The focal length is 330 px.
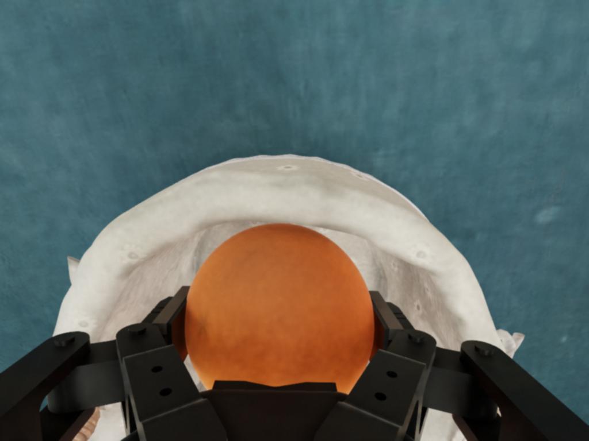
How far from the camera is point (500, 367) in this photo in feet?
0.299

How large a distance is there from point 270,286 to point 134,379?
46 millimetres

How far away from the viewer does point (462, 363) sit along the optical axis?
10.0cm

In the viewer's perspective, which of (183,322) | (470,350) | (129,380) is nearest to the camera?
(129,380)

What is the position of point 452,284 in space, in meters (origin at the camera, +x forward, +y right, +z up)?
(0.120, 0.057, -0.023)

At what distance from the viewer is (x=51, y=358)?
0.089m

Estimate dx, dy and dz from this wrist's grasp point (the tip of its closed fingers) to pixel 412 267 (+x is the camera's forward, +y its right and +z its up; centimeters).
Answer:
(3.0, 7.1, 1.4)

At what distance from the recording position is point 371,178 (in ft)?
0.474

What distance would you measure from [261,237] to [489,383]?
0.081m

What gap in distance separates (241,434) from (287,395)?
0.015 metres

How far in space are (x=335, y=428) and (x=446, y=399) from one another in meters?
0.058

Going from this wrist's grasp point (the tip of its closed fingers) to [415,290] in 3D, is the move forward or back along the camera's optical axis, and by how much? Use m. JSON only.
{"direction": "forward", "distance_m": 0.034}

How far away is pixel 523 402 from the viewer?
7.8cm

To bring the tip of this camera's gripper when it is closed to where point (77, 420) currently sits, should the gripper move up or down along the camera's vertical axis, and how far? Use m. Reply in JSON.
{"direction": "down", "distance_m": 0.017}

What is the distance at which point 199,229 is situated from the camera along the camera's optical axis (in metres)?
0.119

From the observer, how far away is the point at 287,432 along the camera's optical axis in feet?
0.225

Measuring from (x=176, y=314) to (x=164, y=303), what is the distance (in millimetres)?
21

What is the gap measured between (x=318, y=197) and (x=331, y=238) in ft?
0.435

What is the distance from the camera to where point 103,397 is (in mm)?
98

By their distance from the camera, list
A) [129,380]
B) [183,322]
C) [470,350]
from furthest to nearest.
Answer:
[183,322], [470,350], [129,380]

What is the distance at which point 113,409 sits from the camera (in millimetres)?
155

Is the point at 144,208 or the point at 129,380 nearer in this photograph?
the point at 129,380

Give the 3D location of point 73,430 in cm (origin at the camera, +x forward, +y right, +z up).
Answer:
(9.2, -6.1, -5.9)

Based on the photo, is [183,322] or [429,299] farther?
[429,299]

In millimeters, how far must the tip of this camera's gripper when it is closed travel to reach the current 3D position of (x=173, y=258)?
66

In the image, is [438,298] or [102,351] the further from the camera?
[438,298]

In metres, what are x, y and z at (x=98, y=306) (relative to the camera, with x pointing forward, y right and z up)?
(0.127, -0.075, -0.033)
